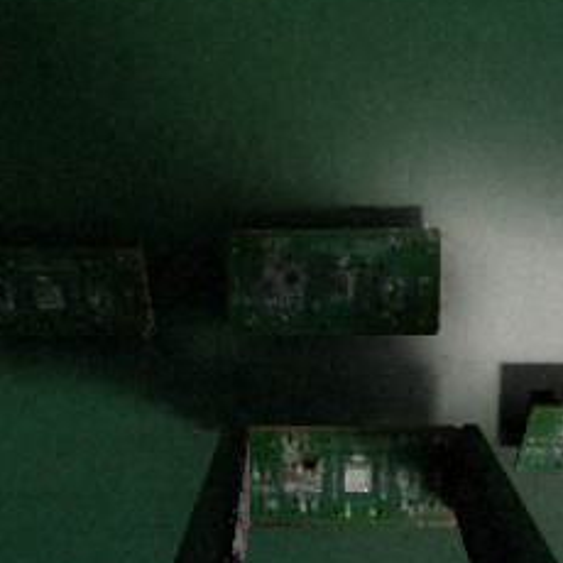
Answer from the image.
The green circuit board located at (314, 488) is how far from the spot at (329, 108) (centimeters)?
10.1 centimetres
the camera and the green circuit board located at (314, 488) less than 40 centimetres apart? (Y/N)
Y
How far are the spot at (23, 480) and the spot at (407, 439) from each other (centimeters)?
12.8 centimetres
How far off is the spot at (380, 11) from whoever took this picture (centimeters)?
18.0 centimetres
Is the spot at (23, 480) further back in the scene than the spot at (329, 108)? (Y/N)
Y
